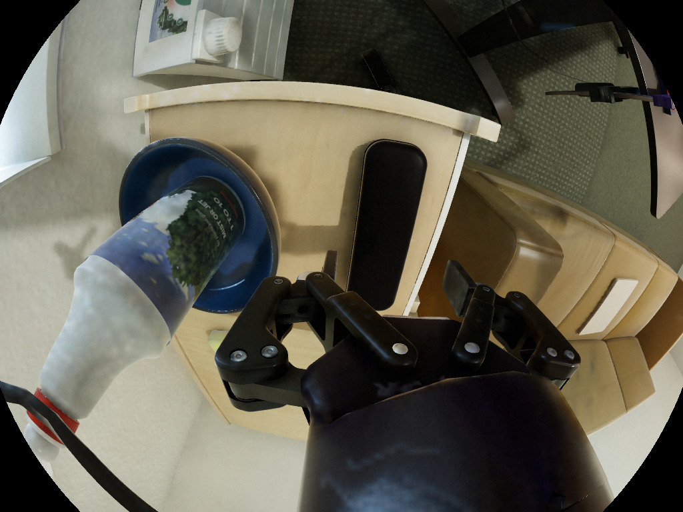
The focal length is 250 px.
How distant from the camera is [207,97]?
0.604 feet

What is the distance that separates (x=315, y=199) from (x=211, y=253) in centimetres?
11.3

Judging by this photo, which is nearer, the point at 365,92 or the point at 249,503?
the point at 365,92

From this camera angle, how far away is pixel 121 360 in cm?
9.9

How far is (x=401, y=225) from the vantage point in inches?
8.69

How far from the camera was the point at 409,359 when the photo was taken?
0.07 meters

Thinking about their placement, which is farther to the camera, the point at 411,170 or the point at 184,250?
the point at 411,170

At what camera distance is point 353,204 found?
24.5cm

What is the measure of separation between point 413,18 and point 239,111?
838 millimetres

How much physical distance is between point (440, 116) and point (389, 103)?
0.153 feet

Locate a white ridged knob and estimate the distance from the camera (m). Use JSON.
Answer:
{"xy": [227, 34], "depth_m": 0.220}

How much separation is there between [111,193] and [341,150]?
1.198 feet

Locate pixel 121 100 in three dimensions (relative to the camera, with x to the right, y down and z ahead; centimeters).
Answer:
(-33.8, -23.8, 22.6)

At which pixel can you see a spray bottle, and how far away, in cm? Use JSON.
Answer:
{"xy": [139, 287], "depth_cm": 11.1}

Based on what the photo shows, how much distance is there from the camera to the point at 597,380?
590 millimetres

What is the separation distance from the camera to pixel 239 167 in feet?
0.54

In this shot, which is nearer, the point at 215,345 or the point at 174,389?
the point at 215,345

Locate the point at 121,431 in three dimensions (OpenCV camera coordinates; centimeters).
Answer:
(-43.4, 34.7, 27.2)

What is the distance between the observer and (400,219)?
21.8 cm

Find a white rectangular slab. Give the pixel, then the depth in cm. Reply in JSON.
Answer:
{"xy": [605, 313], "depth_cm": 60.2}

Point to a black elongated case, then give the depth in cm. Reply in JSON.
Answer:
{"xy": [385, 163], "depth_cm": 19.6}
